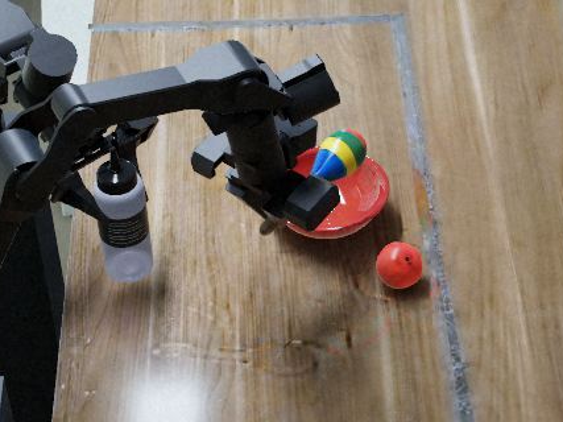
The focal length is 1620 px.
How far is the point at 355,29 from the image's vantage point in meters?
2.435

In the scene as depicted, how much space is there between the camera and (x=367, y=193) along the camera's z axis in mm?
2134

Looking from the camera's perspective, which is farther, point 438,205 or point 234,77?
point 438,205

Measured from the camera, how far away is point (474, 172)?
2192 millimetres

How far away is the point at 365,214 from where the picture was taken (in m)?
2.112

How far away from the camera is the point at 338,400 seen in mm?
1907

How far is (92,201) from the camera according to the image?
192.8 cm

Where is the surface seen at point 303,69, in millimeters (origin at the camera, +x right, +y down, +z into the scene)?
(25, -157, 1799)

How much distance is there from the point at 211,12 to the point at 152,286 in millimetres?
586

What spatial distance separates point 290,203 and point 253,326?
22.2 cm

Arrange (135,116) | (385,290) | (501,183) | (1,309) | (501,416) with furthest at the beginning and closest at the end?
(1,309) → (501,183) → (385,290) → (501,416) → (135,116)

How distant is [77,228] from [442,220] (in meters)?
0.480

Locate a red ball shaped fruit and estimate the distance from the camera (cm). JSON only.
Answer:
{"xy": [389, 265], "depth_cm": 200.1}

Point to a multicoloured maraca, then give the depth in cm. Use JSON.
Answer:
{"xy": [332, 164], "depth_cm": 197.9}

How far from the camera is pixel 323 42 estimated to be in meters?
2.413

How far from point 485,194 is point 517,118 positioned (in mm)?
167

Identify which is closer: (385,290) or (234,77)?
(234,77)

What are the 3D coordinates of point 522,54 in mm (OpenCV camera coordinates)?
(354, -229, 2377)

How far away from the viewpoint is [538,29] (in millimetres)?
2420

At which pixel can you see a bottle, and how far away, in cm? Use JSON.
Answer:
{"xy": [123, 253], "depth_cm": 197.0}
